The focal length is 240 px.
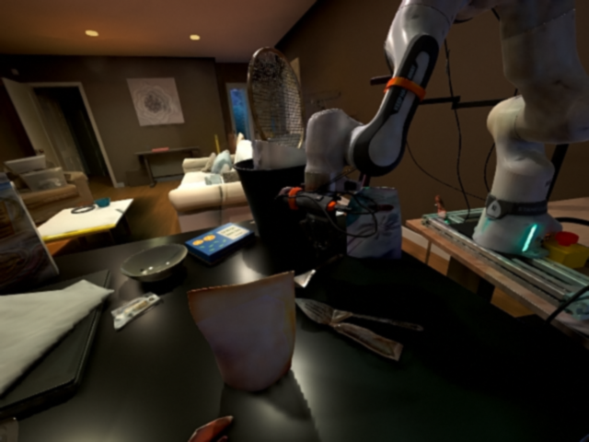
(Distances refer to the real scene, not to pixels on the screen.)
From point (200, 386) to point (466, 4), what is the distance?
2.803ft

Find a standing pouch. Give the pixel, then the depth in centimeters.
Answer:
(265, 348), 35.1 centimeters

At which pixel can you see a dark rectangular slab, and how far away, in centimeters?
(55,372), 40.5 centimeters

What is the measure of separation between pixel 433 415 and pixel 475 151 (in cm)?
181.2

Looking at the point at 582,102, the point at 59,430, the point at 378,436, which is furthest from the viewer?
the point at 582,102

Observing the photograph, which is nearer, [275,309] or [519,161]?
[275,309]

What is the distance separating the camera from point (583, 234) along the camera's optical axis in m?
0.78

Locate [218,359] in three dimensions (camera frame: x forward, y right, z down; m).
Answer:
(0.365, -0.116, 0.212)

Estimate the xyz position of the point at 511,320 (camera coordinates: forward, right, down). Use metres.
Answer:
(0.474, 0.430, 0.198)

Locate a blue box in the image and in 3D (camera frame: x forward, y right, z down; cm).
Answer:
(213, 252), at (72.6, -24.5, 9.6)

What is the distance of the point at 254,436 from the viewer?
32.6cm

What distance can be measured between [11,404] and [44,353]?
0.284 feet

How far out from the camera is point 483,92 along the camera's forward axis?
4.956ft

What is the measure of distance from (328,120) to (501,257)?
576mm

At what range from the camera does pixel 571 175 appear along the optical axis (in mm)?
1218

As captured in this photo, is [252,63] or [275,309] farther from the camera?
[252,63]

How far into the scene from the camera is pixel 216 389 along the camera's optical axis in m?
0.39

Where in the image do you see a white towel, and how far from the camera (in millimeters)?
(29, 311), 506 millimeters

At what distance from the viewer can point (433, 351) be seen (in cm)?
42.4

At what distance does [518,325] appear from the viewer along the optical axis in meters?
0.46

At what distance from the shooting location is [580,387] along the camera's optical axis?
1.169 ft
